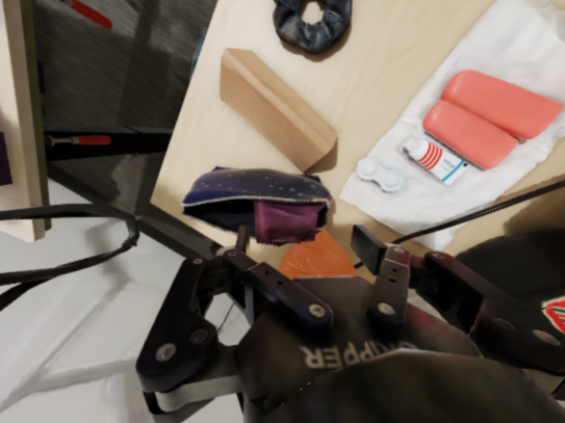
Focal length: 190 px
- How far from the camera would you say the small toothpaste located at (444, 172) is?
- 27.5 centimeters
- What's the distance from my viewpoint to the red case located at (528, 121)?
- 23.7 centimeters
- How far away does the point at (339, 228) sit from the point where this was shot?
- 33.1 centimeters
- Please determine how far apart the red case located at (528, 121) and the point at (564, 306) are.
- 22.9 centimeters
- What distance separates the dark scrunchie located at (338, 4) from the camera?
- 21.2 centimeters
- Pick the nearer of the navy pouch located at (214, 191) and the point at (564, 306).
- the navy pouch located at (214, 191)
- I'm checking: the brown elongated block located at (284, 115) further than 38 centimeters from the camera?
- no
